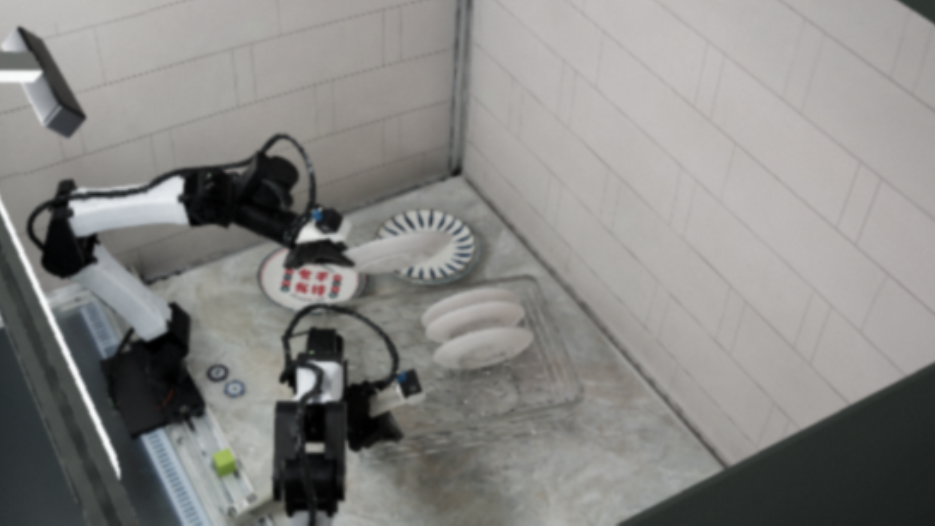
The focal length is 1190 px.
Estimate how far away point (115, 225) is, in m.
1.838
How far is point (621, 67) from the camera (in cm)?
196.5
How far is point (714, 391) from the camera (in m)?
2.032
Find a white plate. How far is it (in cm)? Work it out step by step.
Location: (367, 256)
Edge pixels: (351, 261), (451, 241)
Size in the image = √((451 - 351)² + (261 - 241)²) = 102 px
Real size ≈ 17.0 cm
Depth = focal length · real size / size in the image = 1190 · 17.0 / 102 = 198.3 cm
